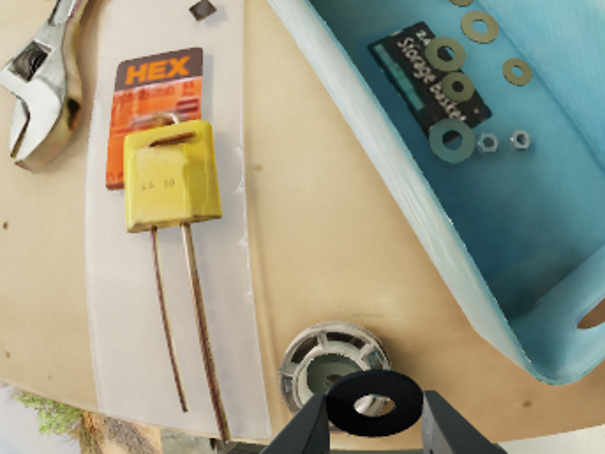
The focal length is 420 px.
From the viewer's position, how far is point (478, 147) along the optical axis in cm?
19.2

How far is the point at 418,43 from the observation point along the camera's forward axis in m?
0.207

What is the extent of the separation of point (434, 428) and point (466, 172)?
0.146 meters

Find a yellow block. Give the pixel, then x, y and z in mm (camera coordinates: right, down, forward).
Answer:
(182,152), at (-57, -34, 194)

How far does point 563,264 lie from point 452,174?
0.073 metres

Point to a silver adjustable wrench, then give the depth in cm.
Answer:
[34, 128], 21.3 cm

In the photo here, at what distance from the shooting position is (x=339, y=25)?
21.4 centimetres

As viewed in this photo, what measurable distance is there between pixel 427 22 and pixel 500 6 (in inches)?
1.70

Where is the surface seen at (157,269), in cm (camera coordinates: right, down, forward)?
(-6.9, 2.1, 19.4)

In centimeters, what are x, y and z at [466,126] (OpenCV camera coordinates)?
(8.1, -5.0, 19.5)

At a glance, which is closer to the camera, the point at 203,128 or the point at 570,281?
the point at 570,281

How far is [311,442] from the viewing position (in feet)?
0.239

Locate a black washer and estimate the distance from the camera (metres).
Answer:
(344, 387), 0.093 metres

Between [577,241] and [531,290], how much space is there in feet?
0.120

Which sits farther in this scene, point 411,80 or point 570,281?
point 411,80

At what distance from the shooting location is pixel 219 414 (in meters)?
0.180

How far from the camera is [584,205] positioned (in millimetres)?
183

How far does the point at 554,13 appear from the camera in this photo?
159 millimetres

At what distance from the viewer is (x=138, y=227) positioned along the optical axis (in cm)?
19.7

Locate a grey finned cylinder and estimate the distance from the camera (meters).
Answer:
(334,341), 0.186 meters
